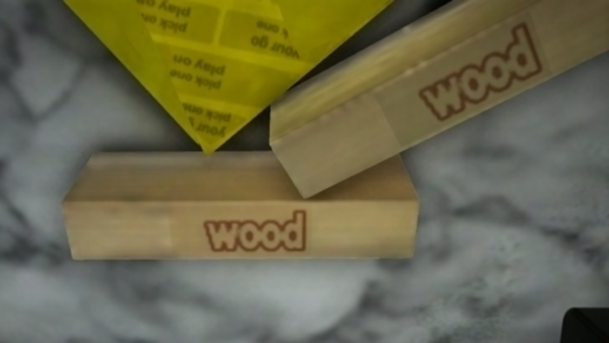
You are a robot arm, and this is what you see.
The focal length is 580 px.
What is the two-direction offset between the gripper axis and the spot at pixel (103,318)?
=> 4.2cm to the left, then 3.7cm down
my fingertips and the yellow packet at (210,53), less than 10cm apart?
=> yes
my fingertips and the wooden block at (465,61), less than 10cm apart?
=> yes
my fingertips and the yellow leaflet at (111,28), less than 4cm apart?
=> no
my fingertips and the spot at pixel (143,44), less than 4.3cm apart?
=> no
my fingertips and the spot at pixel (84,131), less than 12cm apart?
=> yes
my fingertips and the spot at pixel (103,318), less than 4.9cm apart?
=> no
